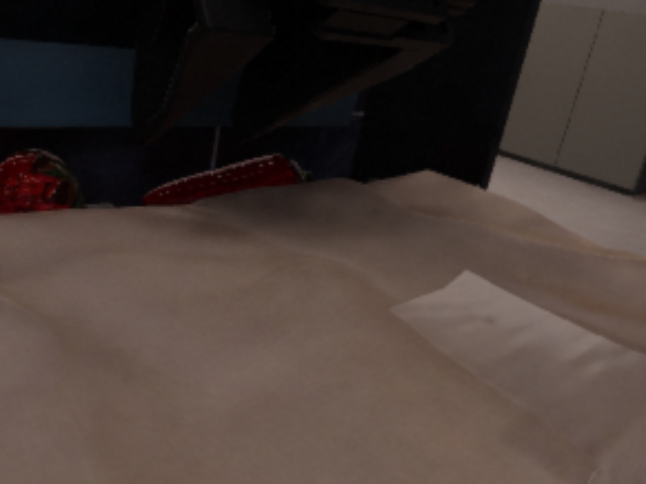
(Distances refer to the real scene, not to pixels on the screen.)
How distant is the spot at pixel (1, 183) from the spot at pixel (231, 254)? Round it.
The spot at pixel (231, 254) and the spot at pixel (1, 183) are 0.10 m apart.
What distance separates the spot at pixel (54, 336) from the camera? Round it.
Along the camera's viewing axis, the spot at pixel (54, 336) is 0.11 m out.
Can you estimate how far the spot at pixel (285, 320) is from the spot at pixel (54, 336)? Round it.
The actual distance between the spot at pixel (54, 336) and the spot at pixel (285, 320) is close to 0.05 m.
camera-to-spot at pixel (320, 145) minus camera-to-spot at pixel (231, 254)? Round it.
From the viewpoint, the spot at pixel (320, 145) is farther than the spot at pixel (231, 254) by approximately 0.20 m.
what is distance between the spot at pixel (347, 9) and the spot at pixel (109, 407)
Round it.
The spot at pixel (347, 9) and the spot at pixel (109, 407) sit about 0.11 m from each other.
